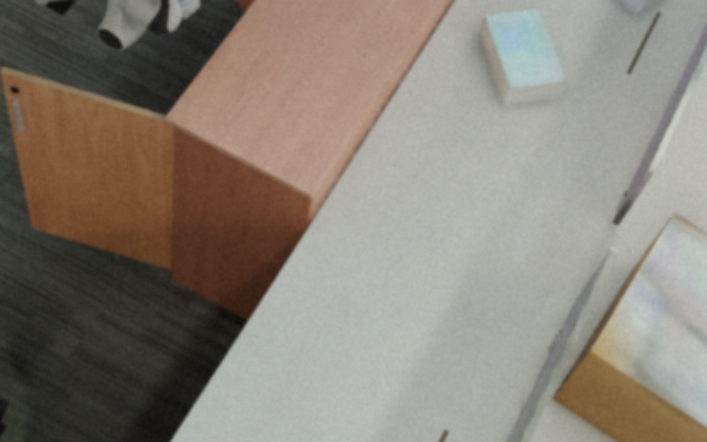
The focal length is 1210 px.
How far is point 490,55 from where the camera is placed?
3339 millimetres

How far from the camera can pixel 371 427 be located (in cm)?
281.6

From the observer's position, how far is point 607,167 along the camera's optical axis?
3.25 m

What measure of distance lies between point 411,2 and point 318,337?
0.96 metres

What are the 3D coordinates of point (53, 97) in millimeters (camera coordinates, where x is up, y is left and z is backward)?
(307, 745, -3027)

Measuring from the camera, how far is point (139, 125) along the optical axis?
3.03 meters

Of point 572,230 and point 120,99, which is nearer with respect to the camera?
point 572,230

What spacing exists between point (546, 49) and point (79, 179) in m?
1.33

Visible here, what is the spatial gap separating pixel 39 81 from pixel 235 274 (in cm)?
82.2

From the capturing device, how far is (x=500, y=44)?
3.29 meters

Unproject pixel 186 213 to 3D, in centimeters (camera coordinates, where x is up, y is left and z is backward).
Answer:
(2.2, 45.5, -332.5)

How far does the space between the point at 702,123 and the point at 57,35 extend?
214.1cm

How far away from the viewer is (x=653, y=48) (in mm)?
3473

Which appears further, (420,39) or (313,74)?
(420,39)

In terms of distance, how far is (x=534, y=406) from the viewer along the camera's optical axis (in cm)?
261.8

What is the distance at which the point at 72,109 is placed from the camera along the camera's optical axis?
305.3 cm

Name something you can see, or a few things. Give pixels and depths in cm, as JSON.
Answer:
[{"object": "wooden panel", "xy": [90, 149], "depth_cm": 320.2}, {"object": "white box", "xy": [516, 62], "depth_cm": 327.1}, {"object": "carton", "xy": [639, 370], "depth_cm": 263.9}]

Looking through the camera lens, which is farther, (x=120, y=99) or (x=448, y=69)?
(x=120, y=99)
